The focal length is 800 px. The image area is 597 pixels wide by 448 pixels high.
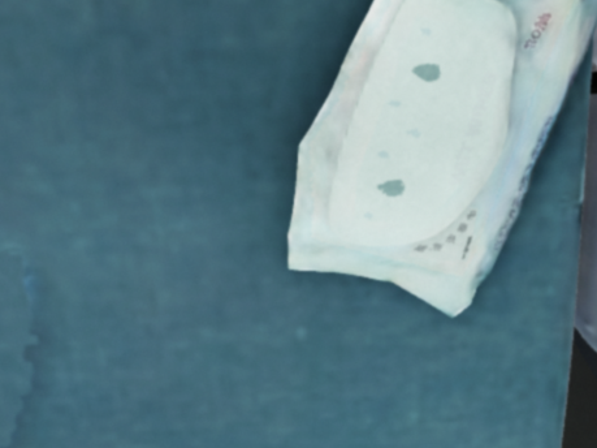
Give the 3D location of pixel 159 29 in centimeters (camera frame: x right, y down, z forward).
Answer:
(-7.1, -9.9, 40.5)

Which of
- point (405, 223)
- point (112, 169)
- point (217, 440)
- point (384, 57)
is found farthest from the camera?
point (217, 440)

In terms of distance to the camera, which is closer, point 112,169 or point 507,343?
point 112,169

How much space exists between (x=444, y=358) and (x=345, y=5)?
0.218m

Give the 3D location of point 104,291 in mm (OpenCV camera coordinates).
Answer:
(-114, 39, 466)

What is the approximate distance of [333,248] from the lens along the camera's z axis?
0.426 meters

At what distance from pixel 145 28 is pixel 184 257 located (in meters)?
0.131

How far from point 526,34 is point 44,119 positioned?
24.9cm

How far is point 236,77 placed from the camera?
416mm

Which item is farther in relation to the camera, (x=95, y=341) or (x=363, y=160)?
(x=95, y=341)

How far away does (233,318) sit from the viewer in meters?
0.474

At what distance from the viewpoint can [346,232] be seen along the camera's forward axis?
0.409 metres

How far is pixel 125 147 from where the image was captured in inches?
16.95

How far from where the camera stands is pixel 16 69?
413 millimetres

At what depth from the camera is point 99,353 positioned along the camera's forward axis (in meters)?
0.483

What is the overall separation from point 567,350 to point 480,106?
0.597 feet

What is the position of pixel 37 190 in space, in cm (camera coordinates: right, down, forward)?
(-14.6, -1.9, 44.0)

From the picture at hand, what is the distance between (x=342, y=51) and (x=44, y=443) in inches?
12.33

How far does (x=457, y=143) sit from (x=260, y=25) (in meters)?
0.115

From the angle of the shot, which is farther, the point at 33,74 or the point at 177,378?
the point at 177,378

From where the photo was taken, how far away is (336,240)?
422mm

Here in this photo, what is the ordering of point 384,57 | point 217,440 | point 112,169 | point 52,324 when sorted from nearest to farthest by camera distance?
point 384,57 < point 112,169 < point 52,324 < point 217,440

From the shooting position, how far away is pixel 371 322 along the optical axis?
0.475 metres
